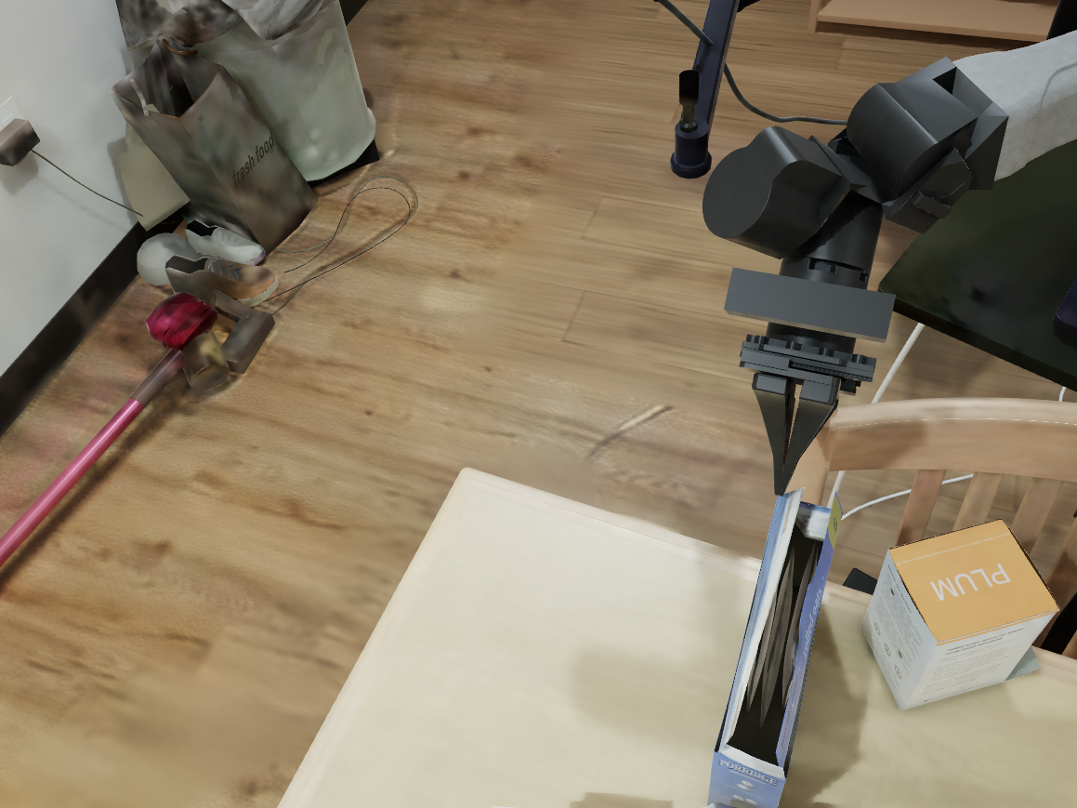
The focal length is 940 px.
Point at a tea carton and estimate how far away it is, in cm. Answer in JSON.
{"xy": [960, 611], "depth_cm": 62.6}
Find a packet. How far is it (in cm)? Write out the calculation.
Position in the image: (785, 590)
Edges: (760, 721), (794, 557)
Apparent size = √((794 - 760)² + (721 - 557)²) = 167 px
Physical size ≈ 12.7 cm
Depth = focal length × physical size / apparent size = 940 × 12.7 / 167 = 71.5 cm
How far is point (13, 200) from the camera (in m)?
1.912
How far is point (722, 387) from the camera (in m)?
1.857
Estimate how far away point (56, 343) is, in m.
2.083
